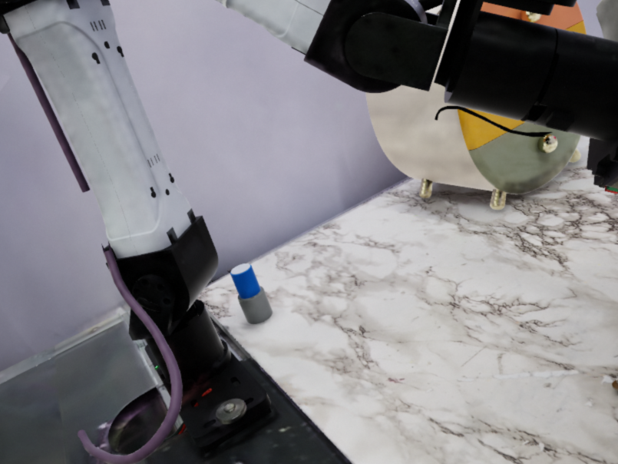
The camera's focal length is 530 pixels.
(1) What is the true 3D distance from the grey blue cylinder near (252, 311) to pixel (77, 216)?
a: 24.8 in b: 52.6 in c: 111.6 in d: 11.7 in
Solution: d
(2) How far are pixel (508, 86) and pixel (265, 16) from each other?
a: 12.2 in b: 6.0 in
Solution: b
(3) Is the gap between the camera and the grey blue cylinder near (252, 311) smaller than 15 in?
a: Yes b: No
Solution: b
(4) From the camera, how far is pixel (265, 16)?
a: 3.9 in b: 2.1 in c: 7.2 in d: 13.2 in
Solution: d
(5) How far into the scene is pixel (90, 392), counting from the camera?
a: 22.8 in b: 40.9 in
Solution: a
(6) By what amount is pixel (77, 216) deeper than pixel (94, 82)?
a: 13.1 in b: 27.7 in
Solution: a
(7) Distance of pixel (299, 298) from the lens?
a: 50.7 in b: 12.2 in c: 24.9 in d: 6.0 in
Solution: c
